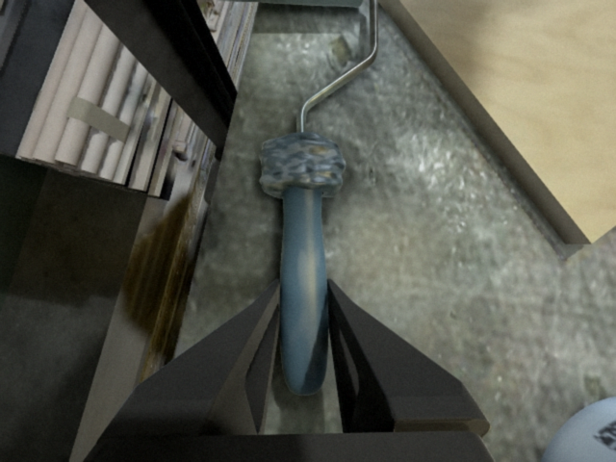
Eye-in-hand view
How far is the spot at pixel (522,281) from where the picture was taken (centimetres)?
12.3 cm.
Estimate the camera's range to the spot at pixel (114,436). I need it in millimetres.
31 mm.
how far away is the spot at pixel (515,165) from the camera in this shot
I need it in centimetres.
12.5 cm.
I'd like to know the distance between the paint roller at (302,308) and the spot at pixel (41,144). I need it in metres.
0.677 m.
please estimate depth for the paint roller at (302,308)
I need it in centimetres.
9.3 cm.
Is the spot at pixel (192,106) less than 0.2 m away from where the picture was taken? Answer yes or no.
No.
